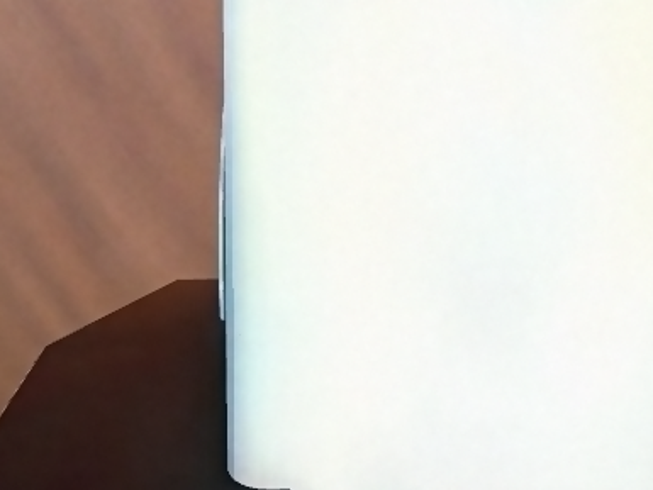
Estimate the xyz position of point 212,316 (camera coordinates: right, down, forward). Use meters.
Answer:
(-0.005, 0.003, 0.073)

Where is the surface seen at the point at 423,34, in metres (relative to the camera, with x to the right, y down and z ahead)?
(0.004, -0.008, 0.057)

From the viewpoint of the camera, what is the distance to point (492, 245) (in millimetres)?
59

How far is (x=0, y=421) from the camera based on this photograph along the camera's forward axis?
0.065 m

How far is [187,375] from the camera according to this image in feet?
0.221

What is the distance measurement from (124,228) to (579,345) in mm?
90

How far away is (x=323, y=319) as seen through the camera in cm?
5.9

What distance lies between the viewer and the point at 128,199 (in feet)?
0.474

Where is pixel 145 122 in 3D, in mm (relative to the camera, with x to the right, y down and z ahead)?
(-17, -11, 143)

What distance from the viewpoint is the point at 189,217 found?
145 millimetres

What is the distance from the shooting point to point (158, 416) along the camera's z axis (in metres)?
0.065

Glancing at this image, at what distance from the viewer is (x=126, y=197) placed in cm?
14.4

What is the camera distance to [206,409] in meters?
0.065
